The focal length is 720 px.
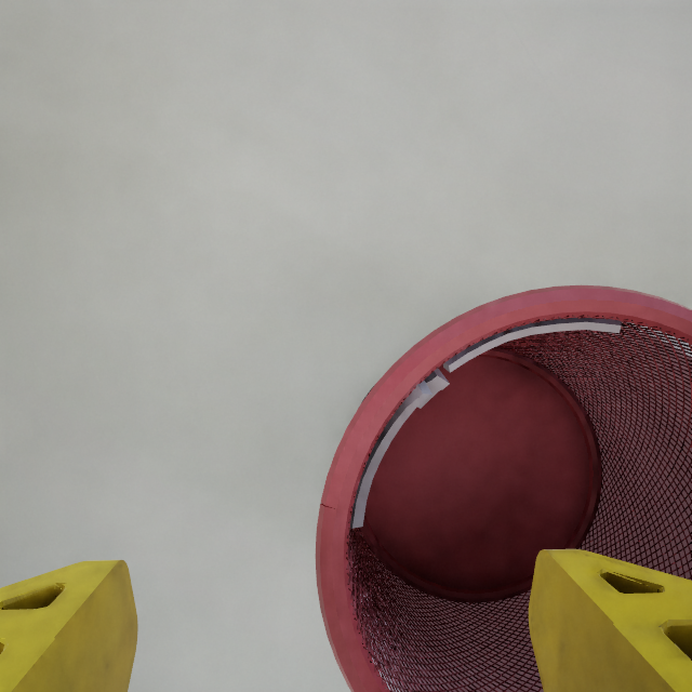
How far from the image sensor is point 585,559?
0.283 ft

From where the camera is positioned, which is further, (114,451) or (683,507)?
(114,451)

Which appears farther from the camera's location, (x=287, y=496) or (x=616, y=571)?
(x=287, y=496)

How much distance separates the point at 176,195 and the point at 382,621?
5.40 inches

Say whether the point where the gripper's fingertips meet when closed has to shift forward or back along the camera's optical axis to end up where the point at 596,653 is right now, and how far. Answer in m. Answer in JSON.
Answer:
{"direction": "back", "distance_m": 0.019}

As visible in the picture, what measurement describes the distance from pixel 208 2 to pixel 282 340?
4.19 inches

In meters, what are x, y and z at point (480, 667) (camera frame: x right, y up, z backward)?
(0.032, -0.075, -0.169)

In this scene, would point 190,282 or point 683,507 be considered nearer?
point 683,507

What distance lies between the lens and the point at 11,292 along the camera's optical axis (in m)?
0.218

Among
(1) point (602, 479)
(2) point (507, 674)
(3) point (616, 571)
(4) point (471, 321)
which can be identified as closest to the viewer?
(3) point (616, 571)

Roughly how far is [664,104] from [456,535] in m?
0.148

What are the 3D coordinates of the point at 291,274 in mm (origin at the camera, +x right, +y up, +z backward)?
(-17, 22, -220)

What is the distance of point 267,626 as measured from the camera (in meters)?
0.217

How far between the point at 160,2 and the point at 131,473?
14.4 centimetres

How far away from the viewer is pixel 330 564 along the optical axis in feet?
0.393

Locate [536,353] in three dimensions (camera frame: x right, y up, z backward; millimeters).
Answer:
(54, -2, -202)

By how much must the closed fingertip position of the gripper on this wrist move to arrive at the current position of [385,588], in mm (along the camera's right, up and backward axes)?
(12, -32, -93)

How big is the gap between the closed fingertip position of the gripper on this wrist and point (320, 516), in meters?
0.028

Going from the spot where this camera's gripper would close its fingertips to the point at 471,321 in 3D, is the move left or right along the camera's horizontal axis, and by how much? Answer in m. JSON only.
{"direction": "right", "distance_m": 0.023}

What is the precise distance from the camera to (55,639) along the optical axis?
6.9 centimetres

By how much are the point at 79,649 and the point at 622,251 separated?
7.70 inches

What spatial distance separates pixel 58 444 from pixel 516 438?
0.453ft

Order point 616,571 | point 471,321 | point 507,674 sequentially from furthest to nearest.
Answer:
1. point 507,674
2. point 471,321
3. point 616,571

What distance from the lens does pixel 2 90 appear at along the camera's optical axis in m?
0.219

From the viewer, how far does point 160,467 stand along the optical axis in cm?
21.7

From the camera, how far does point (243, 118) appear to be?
0.221m

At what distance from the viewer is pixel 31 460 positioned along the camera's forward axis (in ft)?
0.710
